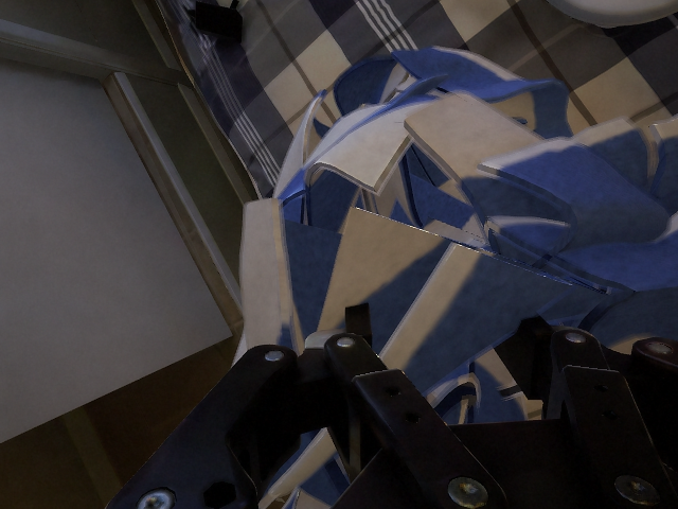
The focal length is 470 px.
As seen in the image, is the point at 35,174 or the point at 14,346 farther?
the point at 35,174

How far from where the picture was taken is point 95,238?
1.16 m

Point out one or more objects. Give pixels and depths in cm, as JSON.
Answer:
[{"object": "small black box", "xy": [220, 23], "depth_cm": 88.0}]

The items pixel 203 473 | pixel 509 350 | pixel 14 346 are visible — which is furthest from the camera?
pixel 14 346

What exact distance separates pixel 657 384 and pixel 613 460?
51mm

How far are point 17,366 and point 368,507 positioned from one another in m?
1.02

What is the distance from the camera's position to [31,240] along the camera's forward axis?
1.02 meters

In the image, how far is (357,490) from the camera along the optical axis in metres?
0.08

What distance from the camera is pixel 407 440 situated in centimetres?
8.2

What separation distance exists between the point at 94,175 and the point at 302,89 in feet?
2.36

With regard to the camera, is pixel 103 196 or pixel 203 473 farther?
pixel 103 196

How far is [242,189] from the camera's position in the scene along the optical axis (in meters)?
1.69

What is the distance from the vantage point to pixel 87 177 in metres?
1.23

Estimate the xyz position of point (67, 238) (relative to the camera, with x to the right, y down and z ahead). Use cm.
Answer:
(-63.0, -3.8, 109.6)

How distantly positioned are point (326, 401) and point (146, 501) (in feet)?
0.19

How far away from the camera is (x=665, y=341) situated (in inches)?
4.76

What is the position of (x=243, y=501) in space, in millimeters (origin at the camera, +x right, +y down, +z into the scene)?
(-15, 39, 75)

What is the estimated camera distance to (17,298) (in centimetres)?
94.1
